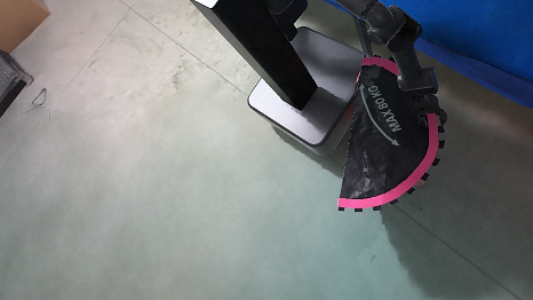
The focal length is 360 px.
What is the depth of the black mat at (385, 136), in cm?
154.3
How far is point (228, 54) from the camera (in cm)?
282.5
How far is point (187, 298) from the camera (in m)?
2.27
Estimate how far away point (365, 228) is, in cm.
202.9
